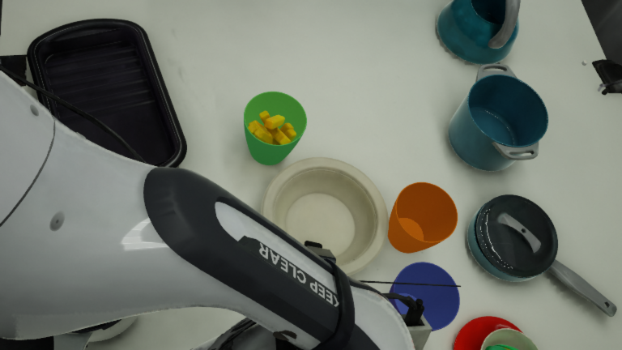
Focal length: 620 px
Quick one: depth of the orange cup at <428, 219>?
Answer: 798 mm
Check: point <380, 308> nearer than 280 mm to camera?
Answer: No
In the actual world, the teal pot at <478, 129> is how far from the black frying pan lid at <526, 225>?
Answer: 139 mm
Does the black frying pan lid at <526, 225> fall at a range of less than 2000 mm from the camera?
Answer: Yes
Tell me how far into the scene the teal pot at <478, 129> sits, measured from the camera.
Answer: 803 mm
